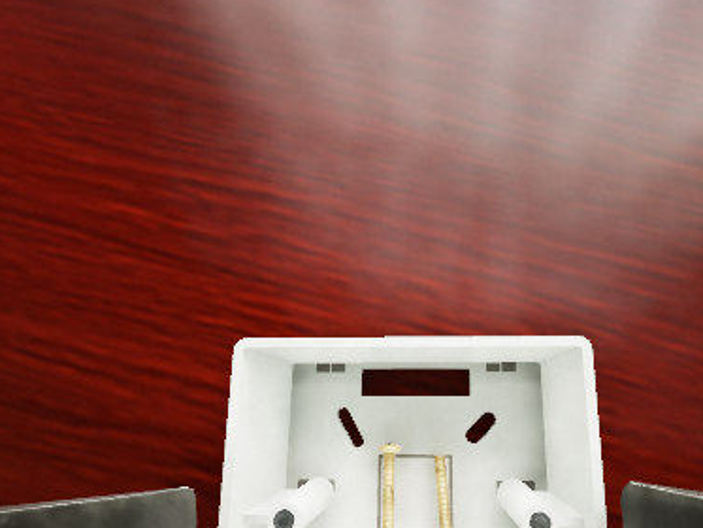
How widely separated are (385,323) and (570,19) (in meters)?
0.14

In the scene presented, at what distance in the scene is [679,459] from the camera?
3.38 inches

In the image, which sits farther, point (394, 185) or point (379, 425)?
point (394, 185)

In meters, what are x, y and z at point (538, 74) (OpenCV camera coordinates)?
(0.076, -0.069, 0.148)

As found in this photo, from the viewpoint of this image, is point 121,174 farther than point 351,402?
Yes

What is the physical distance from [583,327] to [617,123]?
8.0 centimetres

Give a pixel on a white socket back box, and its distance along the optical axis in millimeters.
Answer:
[528,498], 74 millimeters

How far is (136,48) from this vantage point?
0.19 meters

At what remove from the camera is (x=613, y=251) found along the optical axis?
0.12 meters

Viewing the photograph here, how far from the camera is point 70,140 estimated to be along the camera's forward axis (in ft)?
0.59

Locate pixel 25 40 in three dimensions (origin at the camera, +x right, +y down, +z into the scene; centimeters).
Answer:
(-12.7, -8.4, 20.4)

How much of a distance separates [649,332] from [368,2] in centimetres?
16.9

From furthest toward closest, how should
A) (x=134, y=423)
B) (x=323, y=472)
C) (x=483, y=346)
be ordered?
1. (x=134, y=423)
2. (x=323, y=472)
3. (x=483, y=346)

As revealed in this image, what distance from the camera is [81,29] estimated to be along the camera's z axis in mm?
200

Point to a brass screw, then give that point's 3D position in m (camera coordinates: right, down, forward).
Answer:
(443, 491), at (0.028, 0.069, 0.093)

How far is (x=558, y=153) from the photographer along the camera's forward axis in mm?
134

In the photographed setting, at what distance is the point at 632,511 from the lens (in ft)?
0.18

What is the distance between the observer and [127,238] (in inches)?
6.22

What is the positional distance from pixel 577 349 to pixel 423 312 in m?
0.05
